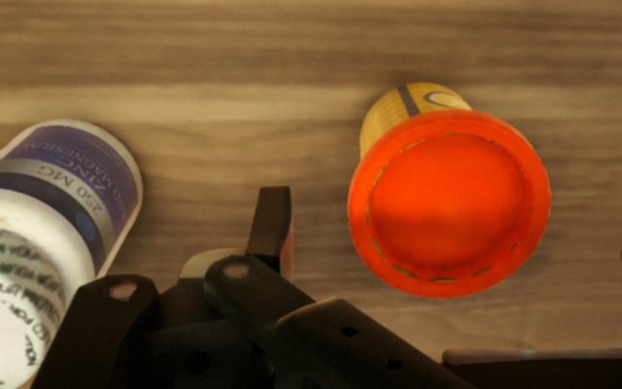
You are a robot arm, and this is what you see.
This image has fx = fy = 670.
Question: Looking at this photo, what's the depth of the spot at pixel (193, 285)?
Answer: 0.120 m

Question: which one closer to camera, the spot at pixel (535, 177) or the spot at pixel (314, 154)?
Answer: the spot at pixel (535, 177)

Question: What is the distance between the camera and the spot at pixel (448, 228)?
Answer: 0.176 m

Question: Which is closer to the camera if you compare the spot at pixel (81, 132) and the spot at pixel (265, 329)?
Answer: the spot at pixel (265, 329)

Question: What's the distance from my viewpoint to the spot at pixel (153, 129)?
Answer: 0.217 m

